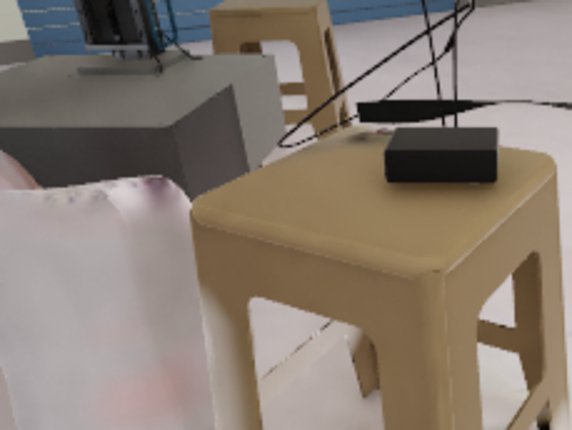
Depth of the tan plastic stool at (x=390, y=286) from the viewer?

0.538 m

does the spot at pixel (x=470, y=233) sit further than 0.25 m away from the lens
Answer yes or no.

yes

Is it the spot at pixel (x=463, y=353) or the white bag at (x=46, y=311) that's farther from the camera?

the white bag at (x=46, y=311)

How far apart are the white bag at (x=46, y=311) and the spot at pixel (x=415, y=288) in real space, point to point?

0.539 m

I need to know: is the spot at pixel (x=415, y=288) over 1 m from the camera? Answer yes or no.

no

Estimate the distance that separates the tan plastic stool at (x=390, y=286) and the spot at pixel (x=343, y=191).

0.145 m

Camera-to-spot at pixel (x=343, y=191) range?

0.655 m

